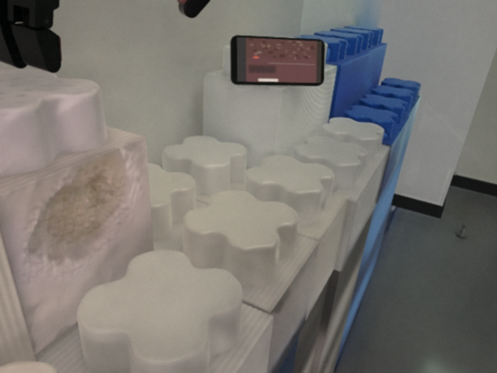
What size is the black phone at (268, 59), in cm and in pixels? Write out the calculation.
Actual size ≈ 15.6 cm
Opposite edges: (230, 59), (324, 61)
Size in pixels = √((324 − 230)² + (61 − 59)²) = 94 px
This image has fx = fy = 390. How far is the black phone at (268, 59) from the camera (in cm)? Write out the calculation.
Depth = focal length × actual size ÷ size in pixels = 390 × 15.6 ÷ 94 = 64.7 cm
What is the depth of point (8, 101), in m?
0.282
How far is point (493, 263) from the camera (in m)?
1.802
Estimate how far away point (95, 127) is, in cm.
33.4
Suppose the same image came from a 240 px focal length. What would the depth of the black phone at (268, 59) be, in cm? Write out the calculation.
Depth = focal length × actual size ÷ size in pixels = 240 × 15.6 ÷ 94 = 39.8 cm
